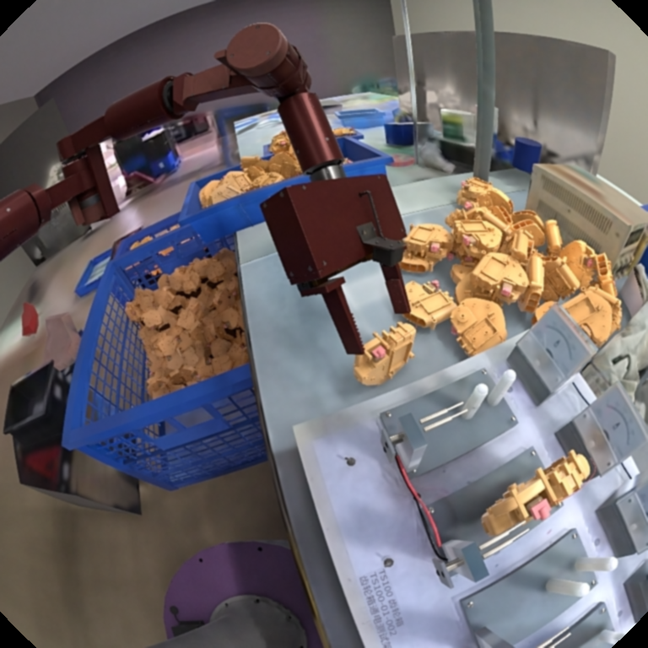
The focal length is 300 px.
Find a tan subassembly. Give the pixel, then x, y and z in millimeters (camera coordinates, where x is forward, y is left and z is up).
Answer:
(380, 360), at (330, -64, -41)

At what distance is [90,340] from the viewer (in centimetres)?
71.5

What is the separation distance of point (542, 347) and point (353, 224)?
8.65 inches

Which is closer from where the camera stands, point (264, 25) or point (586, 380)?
point (264, 25)

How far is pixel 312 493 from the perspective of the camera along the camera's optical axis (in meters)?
0.237

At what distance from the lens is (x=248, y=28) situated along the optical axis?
0.534 feet

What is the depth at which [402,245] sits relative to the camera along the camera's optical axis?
0.898 feet

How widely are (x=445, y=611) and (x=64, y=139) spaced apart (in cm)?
71.6

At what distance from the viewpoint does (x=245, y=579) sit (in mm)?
530

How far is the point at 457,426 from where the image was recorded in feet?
0.800

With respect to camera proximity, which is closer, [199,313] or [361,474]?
[361,474]

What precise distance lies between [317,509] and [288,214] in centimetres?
25.5

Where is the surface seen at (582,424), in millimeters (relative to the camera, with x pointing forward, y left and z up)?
(184, -230, -90)

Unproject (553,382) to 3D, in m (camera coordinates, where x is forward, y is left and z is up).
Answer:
(0.216, -0.213, -0.054)

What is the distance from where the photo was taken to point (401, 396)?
285mm

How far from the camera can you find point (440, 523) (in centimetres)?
19.3

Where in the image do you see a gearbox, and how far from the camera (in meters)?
(535, 285), 0.337 meters

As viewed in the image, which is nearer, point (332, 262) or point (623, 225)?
point (332, 262)

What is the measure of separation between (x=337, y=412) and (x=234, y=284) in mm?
896
